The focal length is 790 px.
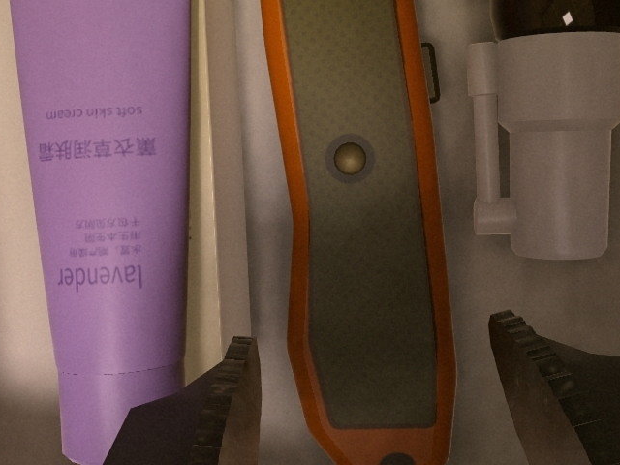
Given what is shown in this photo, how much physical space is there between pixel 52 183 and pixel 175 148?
2.2cm

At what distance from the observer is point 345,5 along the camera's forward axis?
0.488 feet

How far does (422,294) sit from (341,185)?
0.03 metres

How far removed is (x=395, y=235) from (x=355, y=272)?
0.01m

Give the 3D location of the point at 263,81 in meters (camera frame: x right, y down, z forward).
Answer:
(-0.010, -0.032, 0.169)

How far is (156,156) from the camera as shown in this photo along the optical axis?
5.37 inches

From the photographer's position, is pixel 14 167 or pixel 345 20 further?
pixel 14 167

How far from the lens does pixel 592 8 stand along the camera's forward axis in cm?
13.6

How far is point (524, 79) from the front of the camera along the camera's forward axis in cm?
14.2

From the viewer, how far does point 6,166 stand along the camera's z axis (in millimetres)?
179

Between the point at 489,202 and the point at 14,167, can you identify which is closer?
the point at 489,202

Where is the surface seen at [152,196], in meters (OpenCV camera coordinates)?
(-0.027, -0.006, 0.136)

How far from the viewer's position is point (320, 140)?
0.501ft

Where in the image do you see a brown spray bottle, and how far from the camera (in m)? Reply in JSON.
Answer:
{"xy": [487, 211], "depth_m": 0.151}

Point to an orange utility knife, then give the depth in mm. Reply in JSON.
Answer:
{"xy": [372, 226], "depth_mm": 154}

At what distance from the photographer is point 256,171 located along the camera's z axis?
6.78 inches

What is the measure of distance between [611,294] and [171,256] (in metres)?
0.09

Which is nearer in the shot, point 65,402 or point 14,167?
point 65,402

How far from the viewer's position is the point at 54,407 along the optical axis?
0.613 ft
